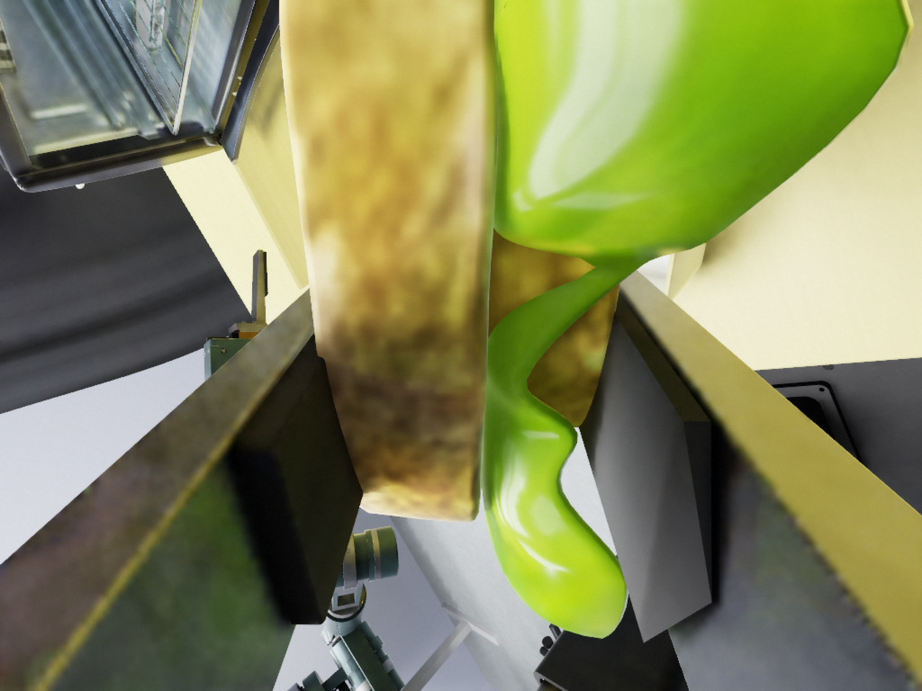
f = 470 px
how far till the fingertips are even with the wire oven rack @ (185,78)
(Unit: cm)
33.8 centimetres
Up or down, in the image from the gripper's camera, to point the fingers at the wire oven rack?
Up
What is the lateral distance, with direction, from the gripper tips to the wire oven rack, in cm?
22.9 centimetres to the left
